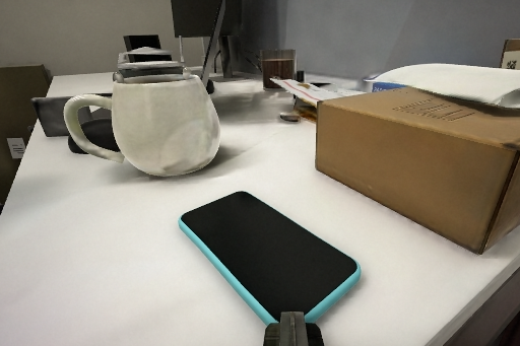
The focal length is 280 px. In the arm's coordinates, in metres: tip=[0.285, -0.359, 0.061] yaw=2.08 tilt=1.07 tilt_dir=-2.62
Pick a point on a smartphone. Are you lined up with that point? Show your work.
Smartphone: at (259, 234)
Where the gripper would land if it went straight down: (293, 341)
Gap right in the image: about -0.023 m
Gap up in the image: about 0.076 m
Image right, in the arm's axes = (cos(yaw), sin(yaw)) = (cos(2.08), sin(2.08)) = (-0.487, 0.873)
Image up, in the arm's axes = (-sin(yaw), cos(yaw)) = (-0.873, -0.487)
Move = gap right * image right + gap up * image up = -0.023 * (-0.487, 0.873) + 0.076 * (-0.873, -0.487) = (-0.055, -0.057) m
New position = tip + move = (0.285, -0.359) + (-0.055, -0.057) = (0.230, -0.416) m
Length of the move = sqrt((-0.055)^2 + (-0.057)^2) = 0.079 m
Lined up (within 0.02 m)? 0.079 >= 0.02, so no
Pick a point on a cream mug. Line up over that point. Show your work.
Cream mug: at (185, 136)
Where the gripper would land if it went straight down: (293, 341)
Gap right in the image: about -0.109 m
Gap up in the image: about 0.192 m
Image right, in the arm's axes = (cos(yaw), sin(yaw)) = (cos(2.08), sin(2.08)) = (-0.487, 0.873)
Image up, in the arm's axes = (-sin(yaw), cos(yaw)) = (-0.873, -0.487)
Move = gap right * image right + gap up * image up = -0.109 * (-0.487, 0.873) + 0.192 * (-0.873, -0.487) = (-0.115, -0.189) m
New position = tip + move = (0.285, -0.359) + (-0.115, -0.189) = (0.170, -0.548) m
Length of the move = sqrt((-0.115)^2 + (-0.189)^2) = 0.221 m
Lined up to begin with (within 0.02 m)? 0.221 >= 0.02, so no
